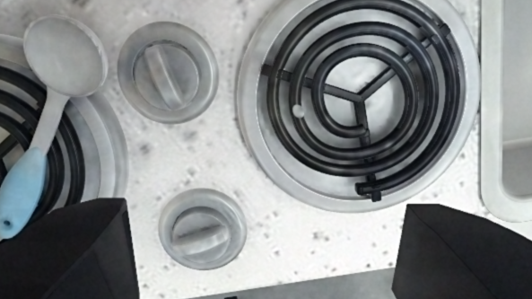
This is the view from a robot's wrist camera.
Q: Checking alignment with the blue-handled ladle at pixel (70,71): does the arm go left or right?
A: left
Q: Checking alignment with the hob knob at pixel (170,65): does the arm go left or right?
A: left
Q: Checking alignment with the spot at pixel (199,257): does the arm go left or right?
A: left
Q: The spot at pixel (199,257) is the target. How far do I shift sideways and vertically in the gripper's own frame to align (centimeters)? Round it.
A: left: 4 cm and down: 9 cm
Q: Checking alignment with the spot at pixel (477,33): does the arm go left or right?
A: right
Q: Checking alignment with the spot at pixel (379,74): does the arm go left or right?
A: right
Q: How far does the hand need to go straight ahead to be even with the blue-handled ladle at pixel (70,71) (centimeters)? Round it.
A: 12 cm
